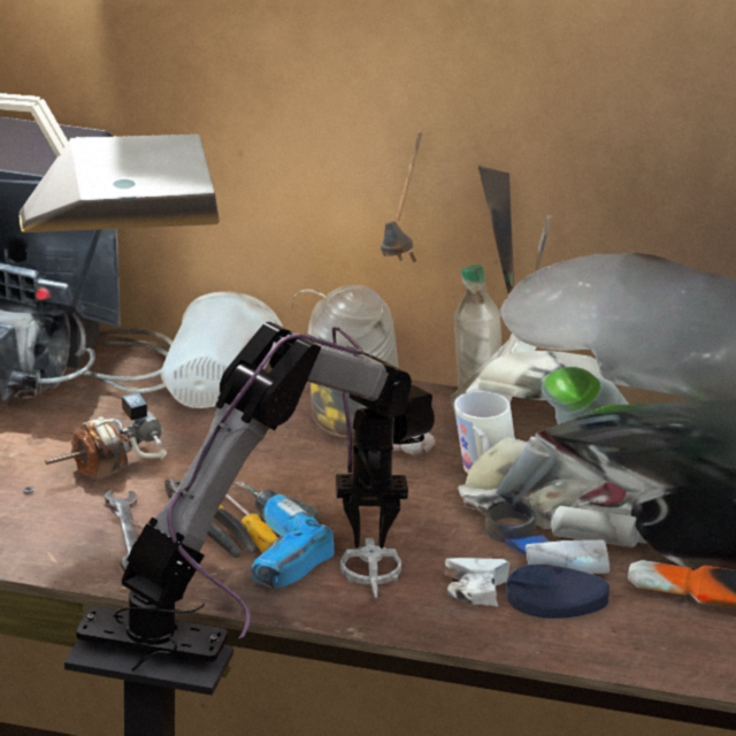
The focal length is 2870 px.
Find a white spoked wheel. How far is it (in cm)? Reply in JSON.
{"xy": [370, 549], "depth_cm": 415.0}
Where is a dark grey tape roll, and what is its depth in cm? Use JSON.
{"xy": [505, 507], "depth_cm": 428.3}
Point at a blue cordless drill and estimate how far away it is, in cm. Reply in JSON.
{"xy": [298, 533], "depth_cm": 415.4}
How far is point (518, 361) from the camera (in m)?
4.391
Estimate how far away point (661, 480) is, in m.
4.216
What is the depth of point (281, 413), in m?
3.882
